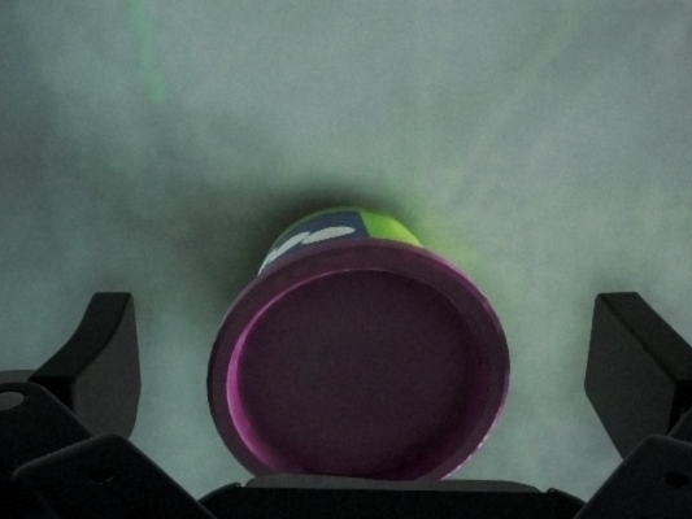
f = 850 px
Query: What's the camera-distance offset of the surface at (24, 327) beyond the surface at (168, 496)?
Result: 108 millimetres
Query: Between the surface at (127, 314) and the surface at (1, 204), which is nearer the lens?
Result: the surface at (127, 314)
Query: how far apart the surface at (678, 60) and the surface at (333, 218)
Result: 79 millimetres
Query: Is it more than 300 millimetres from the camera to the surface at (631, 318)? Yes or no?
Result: no
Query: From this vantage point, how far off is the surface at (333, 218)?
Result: 170 millimetres
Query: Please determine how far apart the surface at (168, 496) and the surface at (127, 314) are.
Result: 68 millimetres
